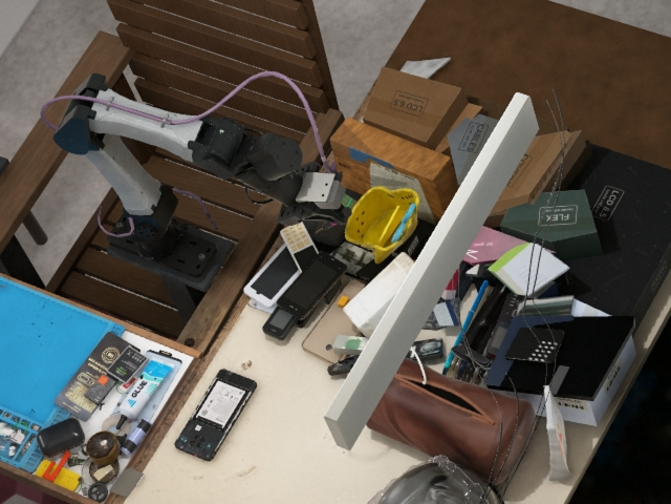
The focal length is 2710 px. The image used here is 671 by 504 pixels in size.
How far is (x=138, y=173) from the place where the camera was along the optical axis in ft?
15.030

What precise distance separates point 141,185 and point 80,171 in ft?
4.323

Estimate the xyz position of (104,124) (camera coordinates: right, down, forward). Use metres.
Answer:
(-0.375, -0.206, 4.399)

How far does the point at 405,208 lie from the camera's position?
467.6 cm

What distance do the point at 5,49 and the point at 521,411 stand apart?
217.6 centimetres

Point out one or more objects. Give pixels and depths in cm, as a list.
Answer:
- black phone [224, 393]: 459.5 cm

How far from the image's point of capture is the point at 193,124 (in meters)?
4.381

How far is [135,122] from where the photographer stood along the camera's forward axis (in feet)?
14.383

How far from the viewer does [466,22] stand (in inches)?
193.59

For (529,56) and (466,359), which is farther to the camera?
(529,56)

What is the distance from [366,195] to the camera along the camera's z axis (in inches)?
184.03

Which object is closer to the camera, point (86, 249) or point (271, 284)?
point (271, 284)

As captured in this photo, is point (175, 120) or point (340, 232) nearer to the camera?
point (175, 120)

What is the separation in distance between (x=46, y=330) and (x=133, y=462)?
331 mm

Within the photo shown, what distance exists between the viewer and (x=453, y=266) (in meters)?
3.669

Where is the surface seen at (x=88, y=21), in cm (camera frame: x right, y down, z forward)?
(-55.6, -51.8, 611.0)

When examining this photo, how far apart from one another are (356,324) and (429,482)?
14.02 inches

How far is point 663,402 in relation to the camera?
5.256m
